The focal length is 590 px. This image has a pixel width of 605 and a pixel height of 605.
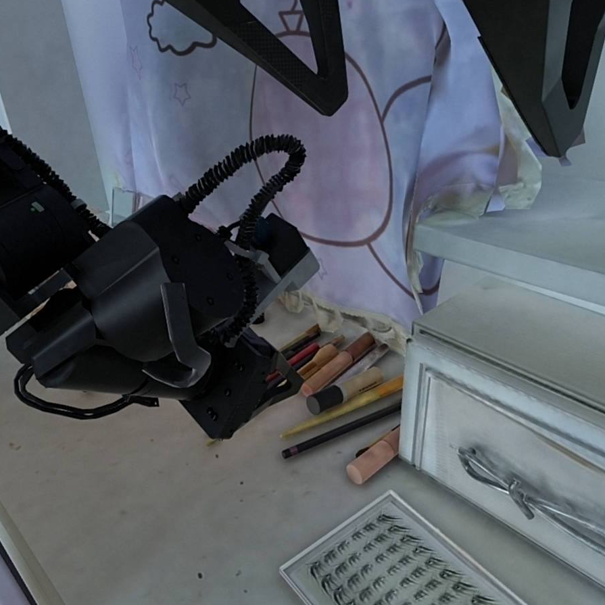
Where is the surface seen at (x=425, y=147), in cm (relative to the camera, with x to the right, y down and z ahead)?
(8.7, -10.9, 41.2)

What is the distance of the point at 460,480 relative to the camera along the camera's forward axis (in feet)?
1.412

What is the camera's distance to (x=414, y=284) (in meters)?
0.461

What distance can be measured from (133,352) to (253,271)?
11.5 cm

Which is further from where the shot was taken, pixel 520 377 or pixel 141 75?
pixel 141 75

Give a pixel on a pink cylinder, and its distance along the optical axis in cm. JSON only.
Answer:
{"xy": [364, 467], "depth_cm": 45.2}

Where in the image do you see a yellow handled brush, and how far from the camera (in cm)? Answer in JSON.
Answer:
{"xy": [374, 395], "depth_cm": 53.5}

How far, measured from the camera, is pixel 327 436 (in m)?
0.497

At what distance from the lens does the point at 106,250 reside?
0.292 meters

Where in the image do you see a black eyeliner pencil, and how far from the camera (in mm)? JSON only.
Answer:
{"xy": [365, 420], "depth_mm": 511}

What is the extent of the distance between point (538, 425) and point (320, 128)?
12.56 inches

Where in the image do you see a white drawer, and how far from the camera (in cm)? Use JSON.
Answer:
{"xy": [481, 443], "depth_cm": 39.9}

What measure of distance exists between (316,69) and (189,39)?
168mm

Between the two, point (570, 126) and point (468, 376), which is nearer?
point (570, 126)

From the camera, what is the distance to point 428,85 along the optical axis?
444 millimetres

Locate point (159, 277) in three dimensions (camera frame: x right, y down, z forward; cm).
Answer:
(-6.8, -1.2, 28.0)

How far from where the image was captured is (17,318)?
302 mm

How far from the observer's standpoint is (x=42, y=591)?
1.311 feet

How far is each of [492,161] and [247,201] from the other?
35.0 centimetres

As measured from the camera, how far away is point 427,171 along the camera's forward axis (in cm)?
40.9

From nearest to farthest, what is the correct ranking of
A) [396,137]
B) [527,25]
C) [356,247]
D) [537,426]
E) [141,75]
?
[527,25] < [537,426] < [396,137] < [356,247] < [141,75]
